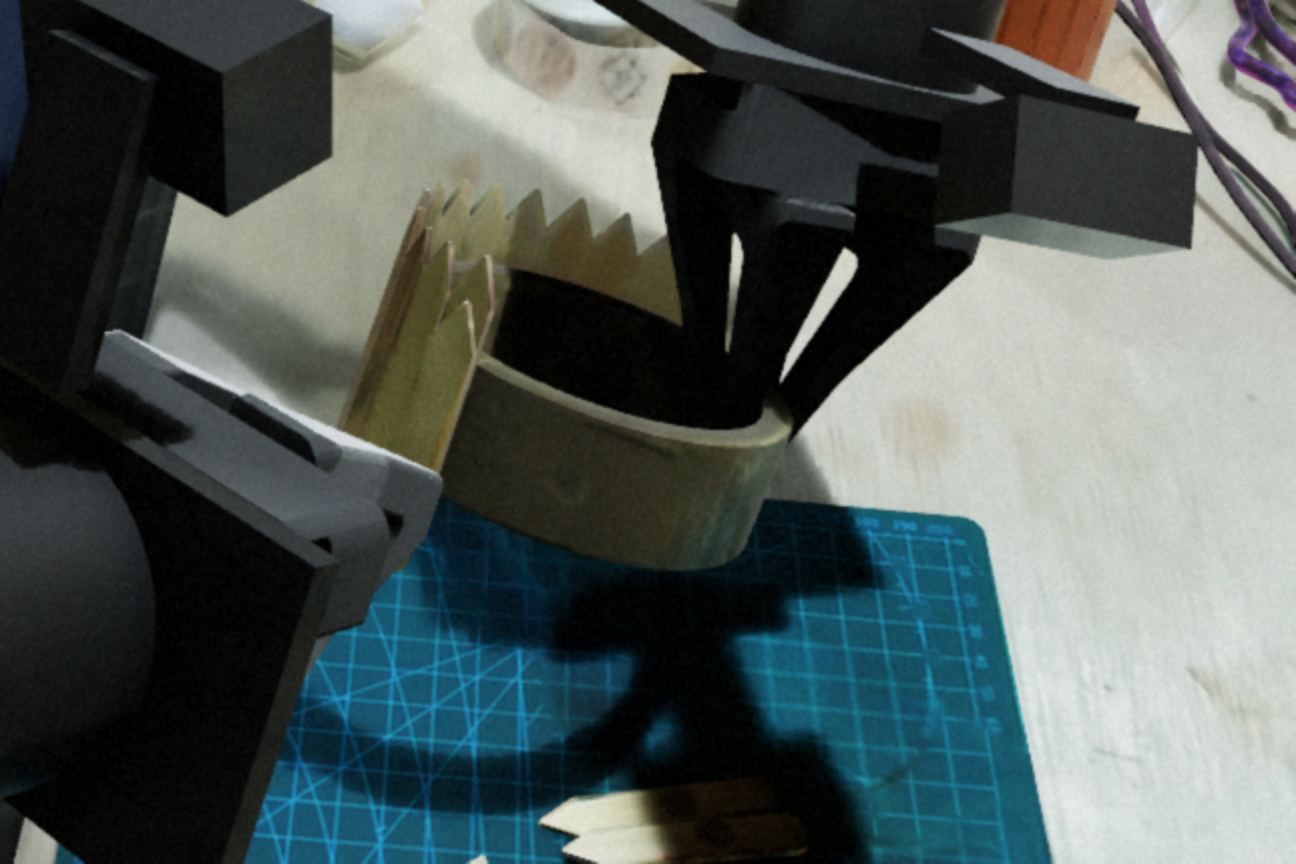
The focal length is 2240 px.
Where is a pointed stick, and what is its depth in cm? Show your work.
Pixel: (668, 842)
Edge pixels: (560, 851), (809, 833)
Apparent span = √((809 - 560)² + (851 - 833)²) = 250 px
Real span ≈ 5.9 cm
Distance = focal length × real span / apparent span = 2240 × 5.9 / 250 = 52.9 cm
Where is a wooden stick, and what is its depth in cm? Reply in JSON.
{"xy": [437, 384], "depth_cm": 42.6}
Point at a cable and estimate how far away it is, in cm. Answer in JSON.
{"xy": [1126, 15], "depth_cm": 77.4}
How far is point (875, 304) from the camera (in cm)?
49.8
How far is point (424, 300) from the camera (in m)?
0.475
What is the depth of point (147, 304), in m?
0.650
